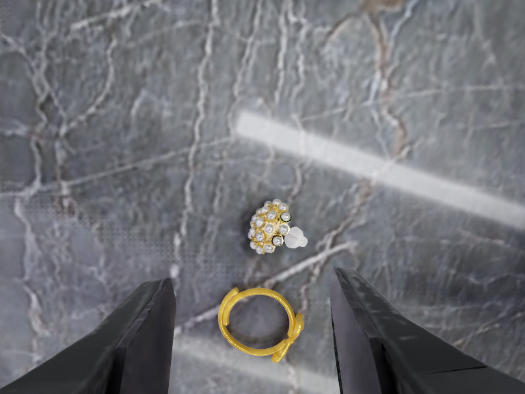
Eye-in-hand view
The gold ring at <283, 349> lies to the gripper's right.
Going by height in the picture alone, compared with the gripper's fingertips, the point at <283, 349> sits lower.
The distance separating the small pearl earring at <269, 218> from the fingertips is 1in.
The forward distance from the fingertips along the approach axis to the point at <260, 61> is 2in.
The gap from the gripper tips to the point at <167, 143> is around 2in.
